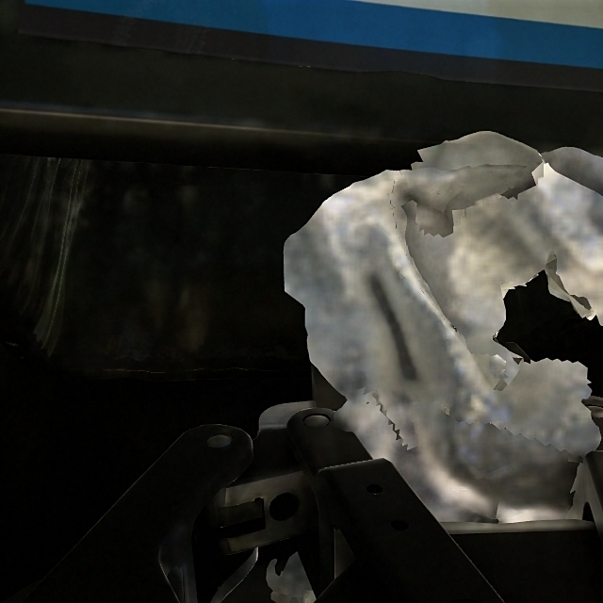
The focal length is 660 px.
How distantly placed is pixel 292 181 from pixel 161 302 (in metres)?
0.157

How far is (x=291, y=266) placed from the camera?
0.152m

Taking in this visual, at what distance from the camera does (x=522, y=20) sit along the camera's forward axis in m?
0.166

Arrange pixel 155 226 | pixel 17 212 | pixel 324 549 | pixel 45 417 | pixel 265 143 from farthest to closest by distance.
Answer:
pixel 45 417, pixel 155 226, pixel 17 212, pixel 265 143, pixel 324 549

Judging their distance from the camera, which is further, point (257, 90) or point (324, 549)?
point (257, 90)

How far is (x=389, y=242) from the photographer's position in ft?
0.432

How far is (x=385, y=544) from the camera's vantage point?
0.086m

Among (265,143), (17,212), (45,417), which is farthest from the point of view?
(45,417)

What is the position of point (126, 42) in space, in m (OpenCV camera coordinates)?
(-0.037, -0.055, 0.140)

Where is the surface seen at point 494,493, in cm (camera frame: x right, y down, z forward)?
(3.3, 3.3, 11.4)

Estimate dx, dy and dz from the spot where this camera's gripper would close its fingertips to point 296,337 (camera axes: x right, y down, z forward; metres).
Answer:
(-0.033, 0.009, 0.364)

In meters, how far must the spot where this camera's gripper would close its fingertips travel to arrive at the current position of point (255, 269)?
0.382

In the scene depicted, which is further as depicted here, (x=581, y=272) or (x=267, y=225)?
(x=267, y=225)

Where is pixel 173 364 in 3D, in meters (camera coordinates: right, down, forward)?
(-0.100, 0.049, 0.516)

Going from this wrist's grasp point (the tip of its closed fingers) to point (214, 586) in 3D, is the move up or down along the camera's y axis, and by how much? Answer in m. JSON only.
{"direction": "down", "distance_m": 0.029}

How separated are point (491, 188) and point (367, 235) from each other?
31 mm

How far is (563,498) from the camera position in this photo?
115 mm

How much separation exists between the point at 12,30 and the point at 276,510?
0.111 m

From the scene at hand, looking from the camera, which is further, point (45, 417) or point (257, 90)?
point (45, 417)

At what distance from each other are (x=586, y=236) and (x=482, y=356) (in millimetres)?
36

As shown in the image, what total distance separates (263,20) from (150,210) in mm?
402

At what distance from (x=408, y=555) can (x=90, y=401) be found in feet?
2.188

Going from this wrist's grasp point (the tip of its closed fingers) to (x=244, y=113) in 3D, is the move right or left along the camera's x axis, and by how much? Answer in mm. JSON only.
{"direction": "left", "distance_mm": 41}

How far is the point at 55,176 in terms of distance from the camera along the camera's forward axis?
1.265 feet

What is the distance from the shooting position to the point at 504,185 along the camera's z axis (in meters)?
0.143

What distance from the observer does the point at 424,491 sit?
0.127m

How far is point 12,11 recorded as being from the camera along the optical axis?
13.7 centimetres
